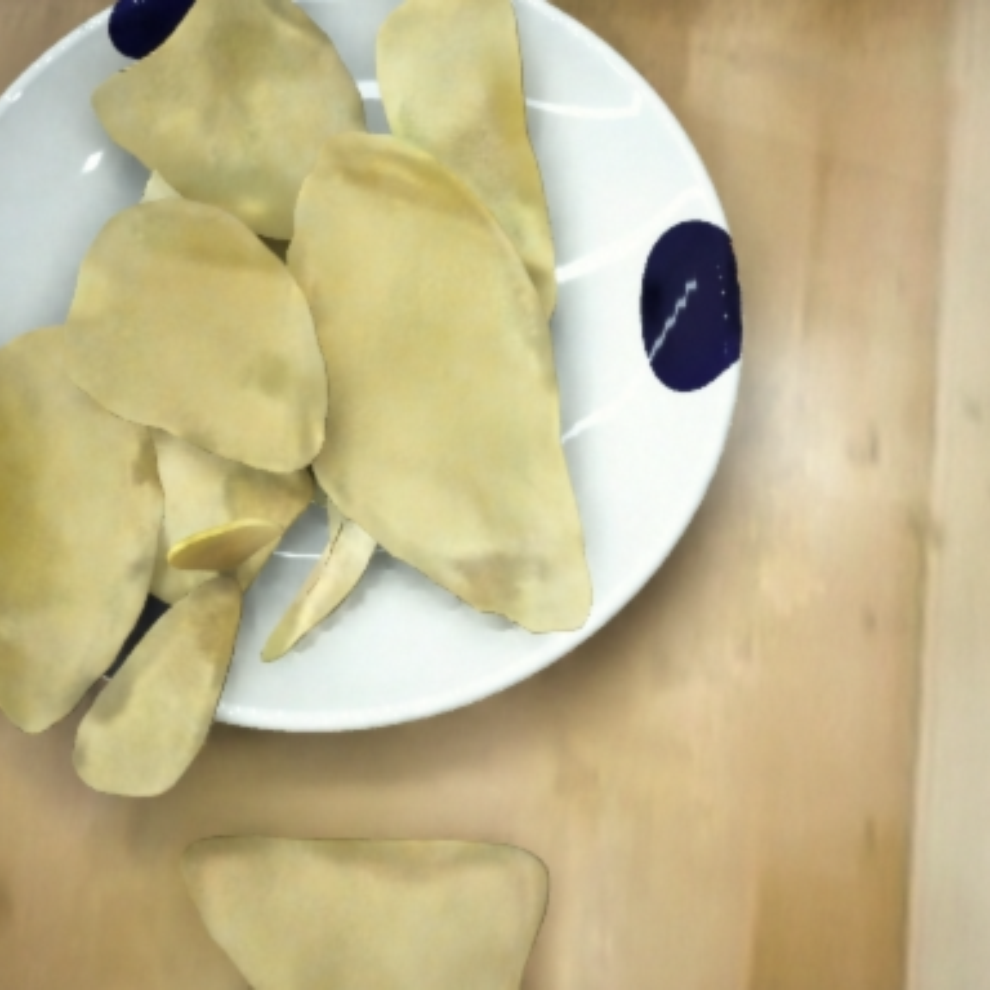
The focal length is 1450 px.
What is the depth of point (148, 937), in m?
0.24
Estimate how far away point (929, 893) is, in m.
0.24
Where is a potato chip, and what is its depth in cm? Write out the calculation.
Position in the image: (155, 723)
Endpoints: (99, 791), (241, 600)
Size in the image = sqrt((241 - 99)^2 + (791 - 600)^2) = 238 px
Physical size: about 3.7 cm
Depth = focal length * physical size / size in the image = 1450 * 3.7 / 238 = 22.5 cm
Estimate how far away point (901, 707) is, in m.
0.25
